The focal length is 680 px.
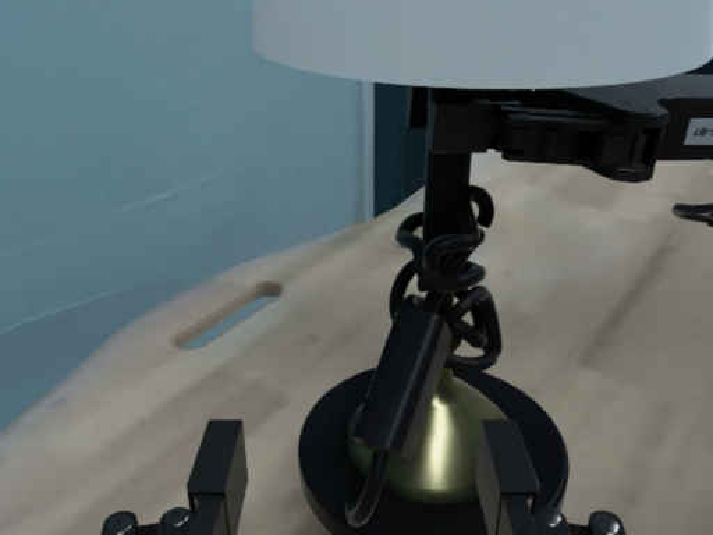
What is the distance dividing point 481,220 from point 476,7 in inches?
4.75

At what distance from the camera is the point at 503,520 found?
129 mm

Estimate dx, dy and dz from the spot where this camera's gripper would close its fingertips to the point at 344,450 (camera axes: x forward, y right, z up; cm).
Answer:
(18.1, -0.7, -4.7)

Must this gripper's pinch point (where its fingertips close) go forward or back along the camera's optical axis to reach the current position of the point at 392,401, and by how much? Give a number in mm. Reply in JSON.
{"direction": "forward", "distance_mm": 104}

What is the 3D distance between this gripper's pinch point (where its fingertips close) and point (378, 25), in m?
0.111

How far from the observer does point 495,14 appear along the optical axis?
0.170 meters

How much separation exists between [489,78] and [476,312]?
0.487ft

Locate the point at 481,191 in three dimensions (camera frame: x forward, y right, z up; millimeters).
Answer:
(270, 50, 30)

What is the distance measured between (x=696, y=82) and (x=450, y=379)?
0.538 ft

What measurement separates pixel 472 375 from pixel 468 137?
0.579 ft

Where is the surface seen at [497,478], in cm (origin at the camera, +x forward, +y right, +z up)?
(13.2, 2.8, -4.1)

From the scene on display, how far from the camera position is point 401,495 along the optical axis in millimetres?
302

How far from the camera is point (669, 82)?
0.275 metres

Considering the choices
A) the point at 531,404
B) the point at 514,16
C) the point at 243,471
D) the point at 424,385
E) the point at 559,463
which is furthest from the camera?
the point at 531,404

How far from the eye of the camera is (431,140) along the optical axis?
0.245 meters

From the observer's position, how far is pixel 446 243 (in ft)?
0.841

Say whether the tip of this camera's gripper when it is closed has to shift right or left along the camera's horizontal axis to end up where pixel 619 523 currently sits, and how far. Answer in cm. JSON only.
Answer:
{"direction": "right", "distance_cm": 4.7}

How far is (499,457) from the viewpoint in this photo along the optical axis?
13.7 centimetres

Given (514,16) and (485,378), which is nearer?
(514,16)

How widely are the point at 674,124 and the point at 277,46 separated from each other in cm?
15.4

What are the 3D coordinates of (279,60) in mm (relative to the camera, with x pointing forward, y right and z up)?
(206, -24, 63)

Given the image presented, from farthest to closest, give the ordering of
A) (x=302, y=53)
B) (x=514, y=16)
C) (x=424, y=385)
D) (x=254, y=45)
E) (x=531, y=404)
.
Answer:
(x=531, y=404) → (x=424, y=385) → (x=254, y=45) → (x=302, y=53) → (x=514, y=16)

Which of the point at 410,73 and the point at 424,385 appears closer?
the point at 410,73

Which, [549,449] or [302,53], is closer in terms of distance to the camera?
[302,53]

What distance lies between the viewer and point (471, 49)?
0.569 feet

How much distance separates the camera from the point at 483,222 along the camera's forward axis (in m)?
0.279
